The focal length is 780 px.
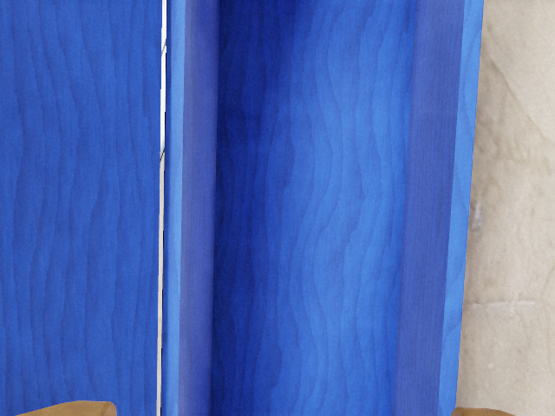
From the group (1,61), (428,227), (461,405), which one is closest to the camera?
(1,61)

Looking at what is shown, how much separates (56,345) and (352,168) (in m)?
0.120

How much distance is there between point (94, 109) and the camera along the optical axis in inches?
5.75

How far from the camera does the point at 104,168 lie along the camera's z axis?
150 millimetres

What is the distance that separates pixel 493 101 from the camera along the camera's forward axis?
244mm

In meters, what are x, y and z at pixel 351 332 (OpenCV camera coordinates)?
(0.023, 0.039, 0.246)

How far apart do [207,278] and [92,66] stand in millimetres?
97

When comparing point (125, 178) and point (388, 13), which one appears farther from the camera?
point (388, 13)

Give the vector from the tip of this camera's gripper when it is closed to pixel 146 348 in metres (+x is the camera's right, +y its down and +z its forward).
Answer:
(-0.029, 0.002, 0.069)

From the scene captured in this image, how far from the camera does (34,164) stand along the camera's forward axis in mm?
135

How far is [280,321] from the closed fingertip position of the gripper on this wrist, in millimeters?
149

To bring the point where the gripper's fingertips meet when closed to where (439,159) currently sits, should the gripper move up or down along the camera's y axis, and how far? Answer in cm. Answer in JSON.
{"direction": "up", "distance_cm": 4.0}

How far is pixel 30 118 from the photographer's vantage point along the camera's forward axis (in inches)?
5.23

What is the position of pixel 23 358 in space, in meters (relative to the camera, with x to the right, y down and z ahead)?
(-0.044, 0.026, 0.137)

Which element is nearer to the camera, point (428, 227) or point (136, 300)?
point (136, 300)

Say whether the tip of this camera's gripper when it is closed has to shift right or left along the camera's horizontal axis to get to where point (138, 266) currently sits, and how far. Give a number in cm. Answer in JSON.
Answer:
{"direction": "left", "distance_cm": 3.0}

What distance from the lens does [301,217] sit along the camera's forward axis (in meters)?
0.241

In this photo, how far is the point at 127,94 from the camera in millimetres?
154

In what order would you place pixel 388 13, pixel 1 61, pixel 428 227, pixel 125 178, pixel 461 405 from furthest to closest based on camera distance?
pixel 461 405
pixel 388 13
pixel 428 227
pixel 125 178
pixel 1 61

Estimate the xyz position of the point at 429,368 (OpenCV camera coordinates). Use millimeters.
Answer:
(36, 38, 187)

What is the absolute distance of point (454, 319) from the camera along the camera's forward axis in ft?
0.564

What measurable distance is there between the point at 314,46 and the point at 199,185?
6.2cm

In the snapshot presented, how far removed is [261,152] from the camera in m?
0.239

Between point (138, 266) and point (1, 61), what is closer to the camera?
point (1, 61)

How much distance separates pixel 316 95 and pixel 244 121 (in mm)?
23

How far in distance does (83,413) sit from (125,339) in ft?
0.242
